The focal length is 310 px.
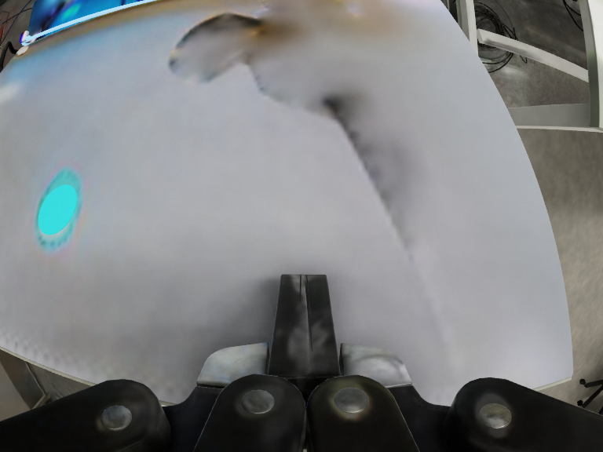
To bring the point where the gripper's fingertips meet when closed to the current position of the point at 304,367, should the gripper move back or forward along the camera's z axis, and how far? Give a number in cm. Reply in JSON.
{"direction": "back", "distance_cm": 3.7}

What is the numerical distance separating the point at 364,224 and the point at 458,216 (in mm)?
35

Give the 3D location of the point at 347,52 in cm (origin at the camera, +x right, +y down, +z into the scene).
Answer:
(2.3, -8.7, 13.5)

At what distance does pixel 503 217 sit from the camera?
3.81 inches

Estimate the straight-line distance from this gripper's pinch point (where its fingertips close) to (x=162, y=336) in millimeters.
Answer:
43

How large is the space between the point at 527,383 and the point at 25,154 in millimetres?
244

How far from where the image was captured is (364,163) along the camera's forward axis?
106 mm

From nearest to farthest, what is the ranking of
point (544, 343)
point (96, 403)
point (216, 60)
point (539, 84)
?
point (96, 403)
point (544, 343)
point (216, 60)
point (539, 84)

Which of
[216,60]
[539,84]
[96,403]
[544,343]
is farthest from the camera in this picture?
[539,84]

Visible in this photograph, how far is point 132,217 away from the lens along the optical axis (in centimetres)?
9.8

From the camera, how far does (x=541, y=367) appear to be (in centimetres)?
7.4

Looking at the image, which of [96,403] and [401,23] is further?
[401,23]

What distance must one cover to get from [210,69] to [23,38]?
0.28 meters

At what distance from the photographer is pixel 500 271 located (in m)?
0.09

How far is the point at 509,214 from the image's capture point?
0.319 feet

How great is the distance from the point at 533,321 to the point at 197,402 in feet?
0.34

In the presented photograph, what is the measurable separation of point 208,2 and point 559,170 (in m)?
1.52

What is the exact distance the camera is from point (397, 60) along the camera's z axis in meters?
0.13

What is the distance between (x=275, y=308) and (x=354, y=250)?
0.097ft

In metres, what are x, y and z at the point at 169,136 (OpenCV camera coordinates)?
(-0.053, -0.036, 0.113)

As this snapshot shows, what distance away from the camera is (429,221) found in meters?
0.10

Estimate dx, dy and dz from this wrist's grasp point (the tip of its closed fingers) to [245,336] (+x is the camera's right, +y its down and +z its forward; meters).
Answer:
(-0.016, 0.009, 0.002)

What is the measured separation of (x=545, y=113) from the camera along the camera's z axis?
18.44 inches

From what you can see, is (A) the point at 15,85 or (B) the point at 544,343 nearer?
(B) the point at 544,343

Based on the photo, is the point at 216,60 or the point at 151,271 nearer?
the point at 151,271

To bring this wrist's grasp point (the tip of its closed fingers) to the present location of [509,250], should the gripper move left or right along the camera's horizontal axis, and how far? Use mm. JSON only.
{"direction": "right", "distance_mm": 74}

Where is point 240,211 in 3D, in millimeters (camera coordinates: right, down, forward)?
(-20, -5, 98)
